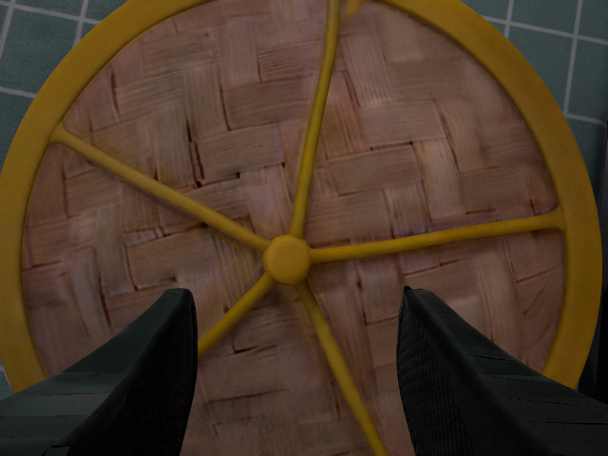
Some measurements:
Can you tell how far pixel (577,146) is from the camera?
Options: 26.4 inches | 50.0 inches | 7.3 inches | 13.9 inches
7.3 inches
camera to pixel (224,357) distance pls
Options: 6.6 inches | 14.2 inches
6.6 inches
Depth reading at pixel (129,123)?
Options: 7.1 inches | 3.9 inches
7.1 inches
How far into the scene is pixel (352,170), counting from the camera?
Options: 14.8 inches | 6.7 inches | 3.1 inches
6.7 inches
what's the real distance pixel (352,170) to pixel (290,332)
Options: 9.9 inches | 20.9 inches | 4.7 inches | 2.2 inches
2.2 inches
